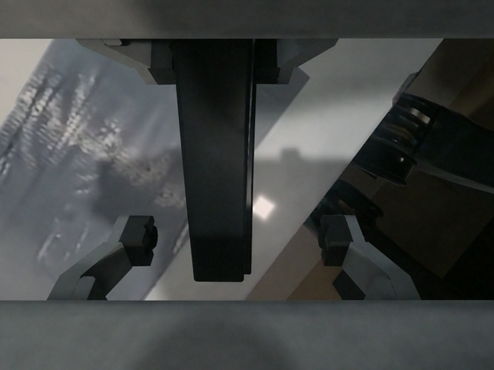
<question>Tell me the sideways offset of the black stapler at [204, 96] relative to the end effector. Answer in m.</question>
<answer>Left by 0.012 meters</answer>
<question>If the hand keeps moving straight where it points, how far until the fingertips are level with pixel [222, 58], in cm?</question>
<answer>1.7 centimeters</answer>
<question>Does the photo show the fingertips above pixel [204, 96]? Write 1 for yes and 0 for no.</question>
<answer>0</answer>
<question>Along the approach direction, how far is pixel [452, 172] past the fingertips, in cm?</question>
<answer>25.8 centimeters</answer>
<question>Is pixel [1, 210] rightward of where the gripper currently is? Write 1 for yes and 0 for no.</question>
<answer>0</answer>
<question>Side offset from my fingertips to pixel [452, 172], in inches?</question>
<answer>Right by 12.4 inches</answer>
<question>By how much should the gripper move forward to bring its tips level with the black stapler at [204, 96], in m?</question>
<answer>0.012 meters</answer>
